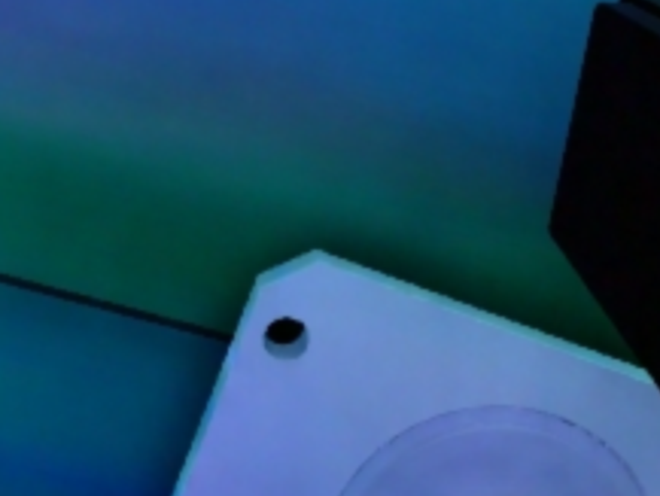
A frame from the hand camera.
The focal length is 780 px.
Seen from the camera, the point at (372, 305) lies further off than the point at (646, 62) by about 2.0 in.
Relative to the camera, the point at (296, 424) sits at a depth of 4.9 in.
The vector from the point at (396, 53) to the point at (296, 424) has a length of 2.4 in.
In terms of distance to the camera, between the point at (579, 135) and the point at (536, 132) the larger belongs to the point at (536, 132).
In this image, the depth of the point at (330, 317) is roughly 4.8 in.
